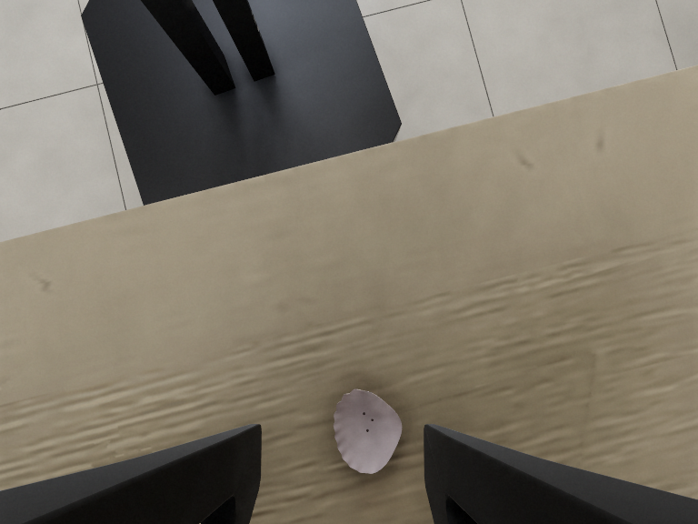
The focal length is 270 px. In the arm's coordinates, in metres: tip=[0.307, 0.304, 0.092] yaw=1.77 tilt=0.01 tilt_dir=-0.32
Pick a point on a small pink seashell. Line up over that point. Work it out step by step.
Small pink seashell: pixel (361, 417)
Where the gripper would land: (345, 395)
Offset right in the image: about 0.005 m
Offset up in the image: about -0.009 m
Image right, in the arm's axes = (cos(yaw), sin(yaw)) = (cos(1.77), sin(1.77)) = (-0.198, 0.980)
Image up, in the arm's axes = (-sin(yaw), cos(yaw)) = (-0.980, -0.198)
Move = offset right * image right + offset up * image up = 0.005 * (-0.198, 0.980) + (-0.009) * (-0.980, -0.198) = (0.008, 0.007) m
New position = tip + move = (0.307, 0.304) + (0.008, 0.007) = (0.315, 0.311) m
Length of the move = sqrt(0.008^2 + 0.007^2) = 0.011 m
Lined up already (within 0.02 m)? 0.011 < 0.02, so yes
